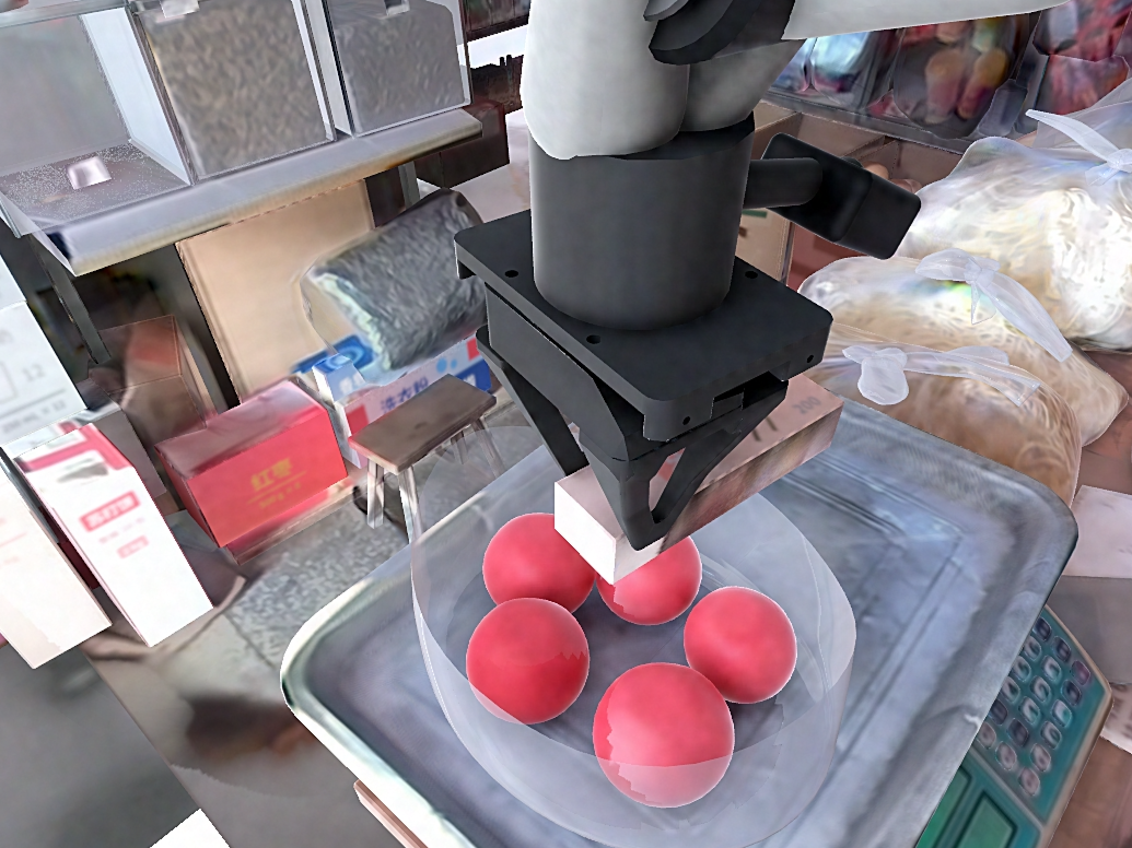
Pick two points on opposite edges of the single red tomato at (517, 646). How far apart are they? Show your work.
Physical span ~ 5.7 cm
Endpoints: (482, 620), (579, 693)
Span in the image = sqrt((579 - 482)**2 + (693 - 620)**2) = 121 px
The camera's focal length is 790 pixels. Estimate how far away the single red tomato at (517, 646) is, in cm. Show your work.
Distance = focal length * physical span / span in the image = 790 * 5.7 / 121 = 37.2 cm
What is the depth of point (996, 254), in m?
0.800
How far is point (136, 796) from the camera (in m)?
1.286
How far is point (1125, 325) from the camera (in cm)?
76.7
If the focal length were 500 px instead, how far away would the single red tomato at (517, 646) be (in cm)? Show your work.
Distance = focal length * physical span / span in the image = 500 * 5.7 / 121 = 23.6 cm
